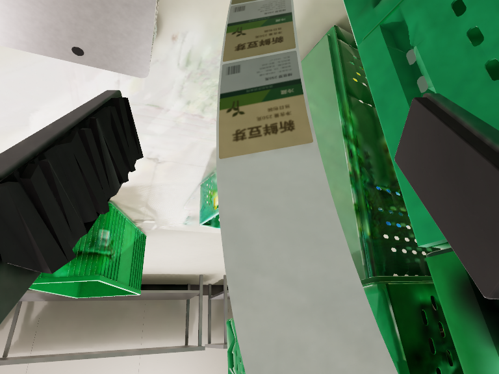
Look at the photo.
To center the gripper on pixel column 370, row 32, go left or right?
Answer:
right
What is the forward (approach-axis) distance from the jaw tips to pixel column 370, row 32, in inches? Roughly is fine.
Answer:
9 inches
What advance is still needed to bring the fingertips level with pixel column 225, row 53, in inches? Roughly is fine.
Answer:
6 inches
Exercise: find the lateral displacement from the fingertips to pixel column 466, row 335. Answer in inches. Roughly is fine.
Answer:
right by 5 inches
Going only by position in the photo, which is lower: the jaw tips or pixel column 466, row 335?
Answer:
pixel column 466, row 335
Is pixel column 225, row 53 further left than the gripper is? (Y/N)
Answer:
Y
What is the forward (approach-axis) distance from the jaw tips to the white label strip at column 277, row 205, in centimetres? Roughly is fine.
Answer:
4 centimetres
